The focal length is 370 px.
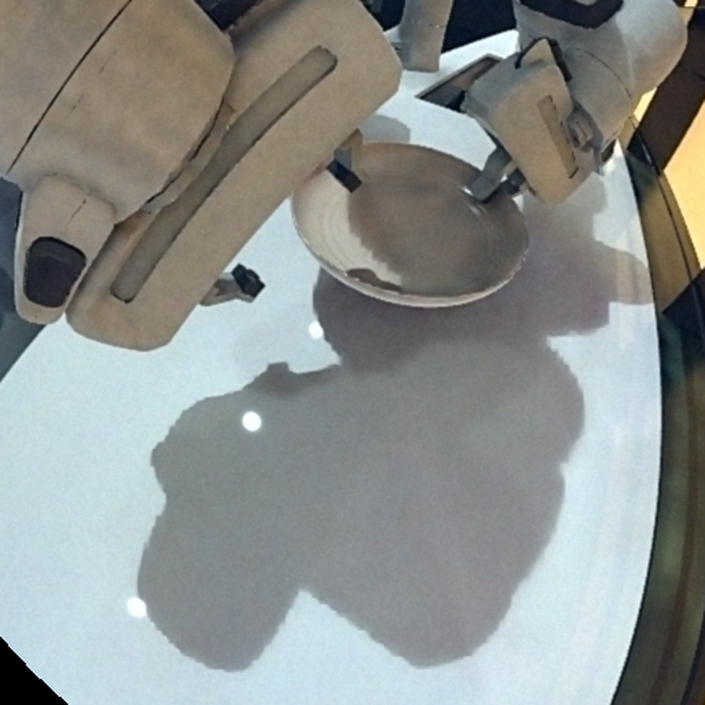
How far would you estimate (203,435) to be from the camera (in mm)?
250

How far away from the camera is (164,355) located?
27.7 centimetres

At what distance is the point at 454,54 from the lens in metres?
0.845

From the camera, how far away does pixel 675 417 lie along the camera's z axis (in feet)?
0.888

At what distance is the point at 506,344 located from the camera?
307mm

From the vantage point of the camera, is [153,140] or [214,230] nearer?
[153,140]

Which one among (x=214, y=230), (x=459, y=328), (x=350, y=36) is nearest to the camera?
(x=350, y=36)

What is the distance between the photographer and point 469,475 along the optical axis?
9.75 inches

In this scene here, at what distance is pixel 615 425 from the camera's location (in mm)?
268

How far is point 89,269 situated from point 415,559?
0.777ft

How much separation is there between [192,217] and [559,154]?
12.28 inches

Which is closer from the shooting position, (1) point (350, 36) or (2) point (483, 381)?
(1) point (350, 36)

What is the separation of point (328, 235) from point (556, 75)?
0.697ft

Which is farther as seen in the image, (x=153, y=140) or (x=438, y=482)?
(x=438, y=482)

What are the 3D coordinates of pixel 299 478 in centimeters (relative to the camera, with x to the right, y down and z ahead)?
(-3.8, 8.6, 24.1)

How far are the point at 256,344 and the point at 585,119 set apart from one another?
0.332 m

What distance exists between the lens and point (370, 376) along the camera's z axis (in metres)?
0.284

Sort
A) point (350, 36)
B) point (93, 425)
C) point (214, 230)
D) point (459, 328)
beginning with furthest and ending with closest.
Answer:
point (459, 328) → point (93, 425) → point (214, 230) → point (350, 36)

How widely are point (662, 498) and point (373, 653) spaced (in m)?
0.266

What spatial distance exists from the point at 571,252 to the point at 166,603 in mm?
522

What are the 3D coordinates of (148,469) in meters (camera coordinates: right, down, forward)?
(-0.147, 0.087, 0.232)

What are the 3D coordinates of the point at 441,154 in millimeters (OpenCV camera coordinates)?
(82, -188, 310)

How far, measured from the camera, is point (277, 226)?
36.0 cm
